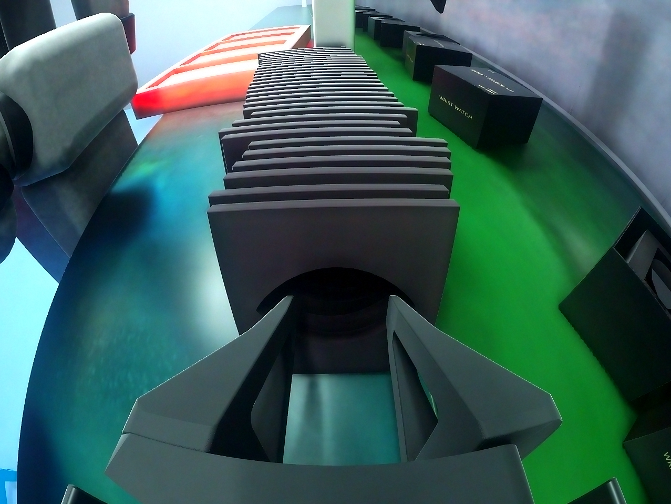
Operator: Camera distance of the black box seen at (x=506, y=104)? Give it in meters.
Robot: around 0.247 m
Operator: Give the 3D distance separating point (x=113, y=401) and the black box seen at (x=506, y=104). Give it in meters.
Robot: around 0.412 m
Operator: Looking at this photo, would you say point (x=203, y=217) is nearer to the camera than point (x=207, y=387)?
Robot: no
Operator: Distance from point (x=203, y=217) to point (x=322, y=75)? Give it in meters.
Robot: around 0.142 m
